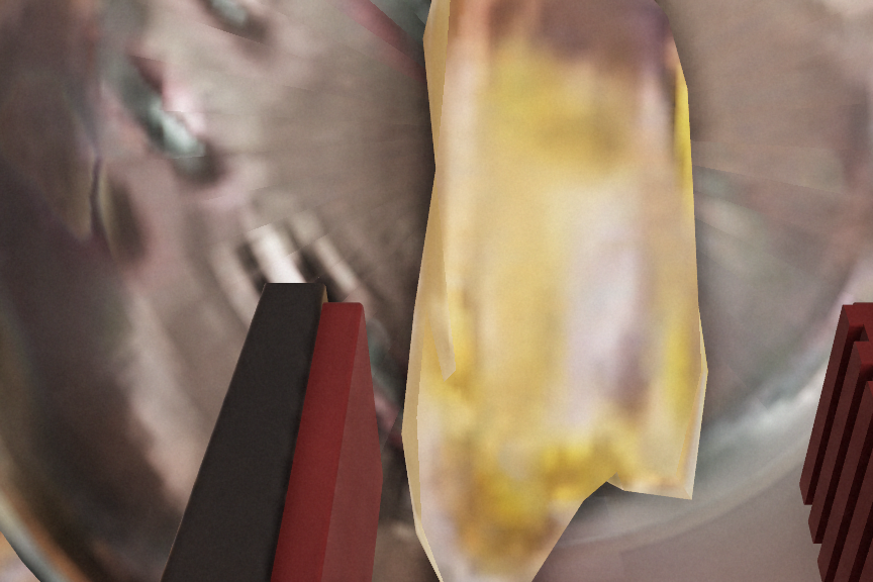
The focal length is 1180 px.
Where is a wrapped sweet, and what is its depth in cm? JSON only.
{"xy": [505, 312], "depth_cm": 13.5}
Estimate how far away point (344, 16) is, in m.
0.147
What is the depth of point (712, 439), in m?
0.155
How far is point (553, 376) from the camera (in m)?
0.138
